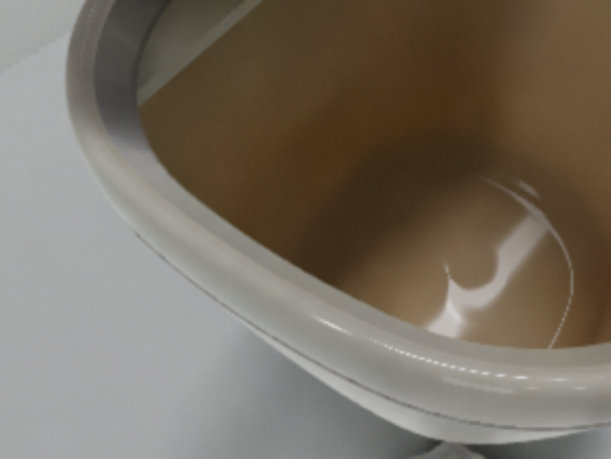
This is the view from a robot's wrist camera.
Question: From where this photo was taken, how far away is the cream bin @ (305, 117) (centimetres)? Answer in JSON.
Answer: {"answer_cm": 17.3}

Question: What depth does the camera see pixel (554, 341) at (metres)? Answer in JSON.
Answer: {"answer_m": 0.168}

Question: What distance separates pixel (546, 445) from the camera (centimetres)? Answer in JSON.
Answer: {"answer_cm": 15.7}

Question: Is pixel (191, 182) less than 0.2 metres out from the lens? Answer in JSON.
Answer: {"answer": true}

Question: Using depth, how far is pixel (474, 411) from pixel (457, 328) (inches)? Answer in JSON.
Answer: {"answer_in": 5.4}

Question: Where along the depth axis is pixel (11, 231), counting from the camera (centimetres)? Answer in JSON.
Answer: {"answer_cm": 26.0}

